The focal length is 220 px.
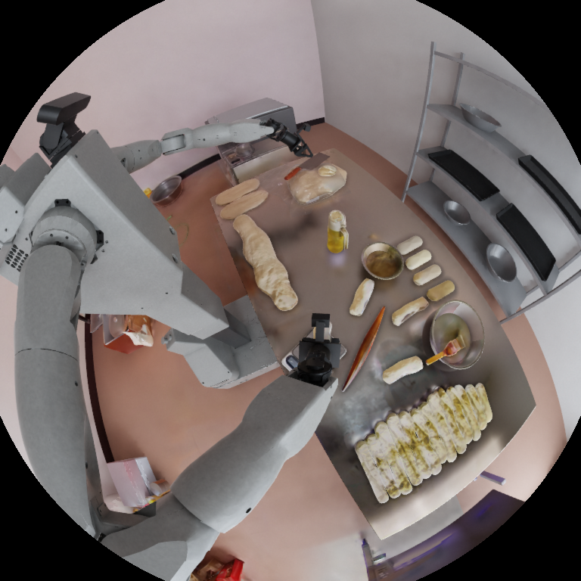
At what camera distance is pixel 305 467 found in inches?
44.39

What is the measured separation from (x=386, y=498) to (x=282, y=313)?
0.76m

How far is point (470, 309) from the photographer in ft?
1.91

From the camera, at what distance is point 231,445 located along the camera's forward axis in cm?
22.8

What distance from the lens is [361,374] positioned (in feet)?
2.10

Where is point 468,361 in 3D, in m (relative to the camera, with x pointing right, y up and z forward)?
(0.596, -0.239, 0.530)

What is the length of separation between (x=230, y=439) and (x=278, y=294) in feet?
1.80

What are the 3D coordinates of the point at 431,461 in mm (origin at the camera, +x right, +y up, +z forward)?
(460, -559, 446)

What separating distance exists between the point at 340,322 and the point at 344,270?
203 millimetres

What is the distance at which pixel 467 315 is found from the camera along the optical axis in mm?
602

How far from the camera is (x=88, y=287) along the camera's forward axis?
38.4 centimetres

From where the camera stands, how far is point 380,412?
0.57m

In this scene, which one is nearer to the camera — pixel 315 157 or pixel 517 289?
pixel 315 157

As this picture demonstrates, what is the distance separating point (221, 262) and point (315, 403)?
1795 millimetres

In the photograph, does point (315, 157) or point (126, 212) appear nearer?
point (126, 212)

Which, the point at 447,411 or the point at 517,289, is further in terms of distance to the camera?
the point at 517,289

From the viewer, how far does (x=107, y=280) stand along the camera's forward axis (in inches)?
16.06
